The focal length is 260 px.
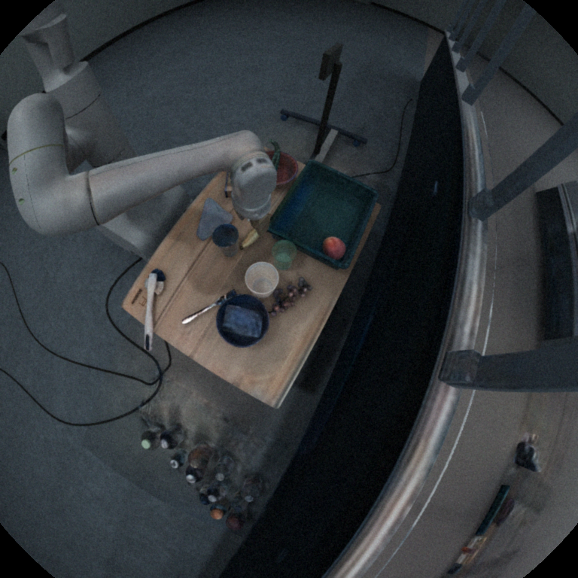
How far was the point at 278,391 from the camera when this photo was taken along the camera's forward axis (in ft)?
2.256

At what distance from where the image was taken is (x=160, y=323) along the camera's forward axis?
2.322 ft

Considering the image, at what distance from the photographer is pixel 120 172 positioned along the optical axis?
292mm

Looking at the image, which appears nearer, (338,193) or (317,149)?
(338,193)

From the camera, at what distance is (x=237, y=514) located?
837 millimetres

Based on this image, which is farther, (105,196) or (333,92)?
(333,92)

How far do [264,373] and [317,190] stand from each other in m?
0.642

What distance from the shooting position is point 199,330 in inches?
28.11

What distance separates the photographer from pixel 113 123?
1.694 feet

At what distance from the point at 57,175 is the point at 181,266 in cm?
53.4

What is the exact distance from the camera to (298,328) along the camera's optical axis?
74.0cm

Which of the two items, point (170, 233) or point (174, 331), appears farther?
point (170, 233)

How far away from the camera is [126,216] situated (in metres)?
0.924

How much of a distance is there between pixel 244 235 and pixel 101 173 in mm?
543

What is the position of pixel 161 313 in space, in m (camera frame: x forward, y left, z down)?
(0.716, 0.390, 0.075)

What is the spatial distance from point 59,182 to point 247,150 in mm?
314

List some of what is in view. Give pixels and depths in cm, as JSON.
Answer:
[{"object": "green tray", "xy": [323, 190], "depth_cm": 87.0}, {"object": "bottle", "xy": [172, 441], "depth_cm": 87.3}, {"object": "grey towel", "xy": [210, 217], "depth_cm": 80.2}, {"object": "blue sponge", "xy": [248, 320], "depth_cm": 67.2}]

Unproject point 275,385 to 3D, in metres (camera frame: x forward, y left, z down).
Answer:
(0.692, 0.037, 0.274)
